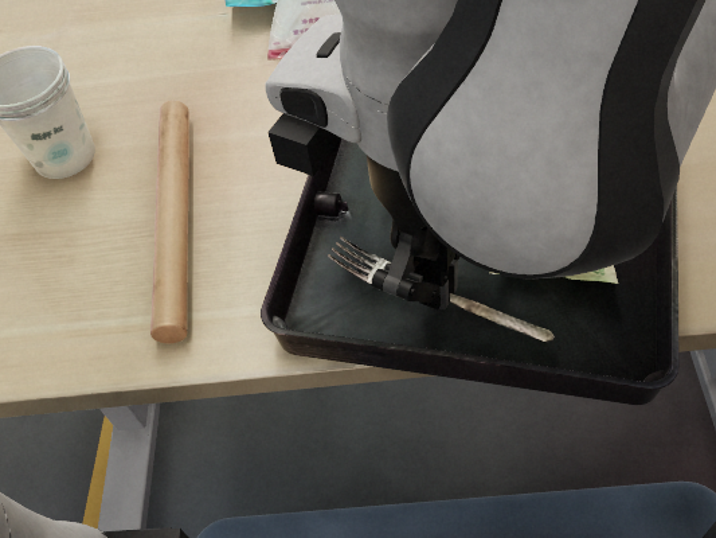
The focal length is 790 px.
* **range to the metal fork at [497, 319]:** 22 in
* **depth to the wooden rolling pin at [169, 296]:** 23 in
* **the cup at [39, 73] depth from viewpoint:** 27 in
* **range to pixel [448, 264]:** 20 in
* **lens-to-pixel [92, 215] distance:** 27 in
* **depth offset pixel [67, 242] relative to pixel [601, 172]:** 17 in
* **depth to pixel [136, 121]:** 29 in
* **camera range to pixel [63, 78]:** 25 in
